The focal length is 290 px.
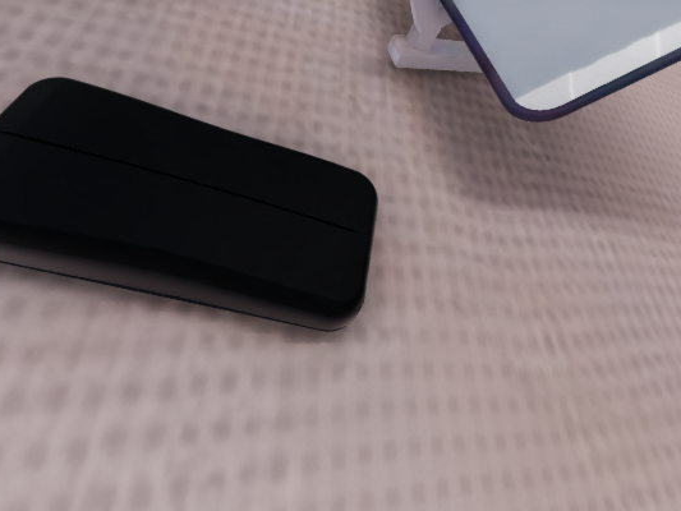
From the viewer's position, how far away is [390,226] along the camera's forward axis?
0.12m

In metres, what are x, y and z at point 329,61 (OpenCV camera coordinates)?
(-0.005, -0.100, 0.150)

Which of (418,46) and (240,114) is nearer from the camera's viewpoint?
(240,114)

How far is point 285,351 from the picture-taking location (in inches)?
3.58

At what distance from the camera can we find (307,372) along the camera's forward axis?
0.295 ft

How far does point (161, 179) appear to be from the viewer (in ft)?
0.26

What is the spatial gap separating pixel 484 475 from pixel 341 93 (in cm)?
16.5

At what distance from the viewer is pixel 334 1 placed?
17.2cm

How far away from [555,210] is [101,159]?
0.19 metres

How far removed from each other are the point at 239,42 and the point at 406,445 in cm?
18.1

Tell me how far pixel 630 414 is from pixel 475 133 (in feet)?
0.48

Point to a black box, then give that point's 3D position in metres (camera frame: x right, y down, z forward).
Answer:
[151, 225], at (-0.047, -0.007, 0.074)

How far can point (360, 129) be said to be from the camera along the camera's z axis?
0.448 feet

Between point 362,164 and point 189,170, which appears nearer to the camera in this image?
point 189,170

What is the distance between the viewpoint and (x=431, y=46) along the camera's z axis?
0.16 metres

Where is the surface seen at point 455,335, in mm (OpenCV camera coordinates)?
(44, 30, 106)

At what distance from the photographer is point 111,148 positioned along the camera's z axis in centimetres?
8.0
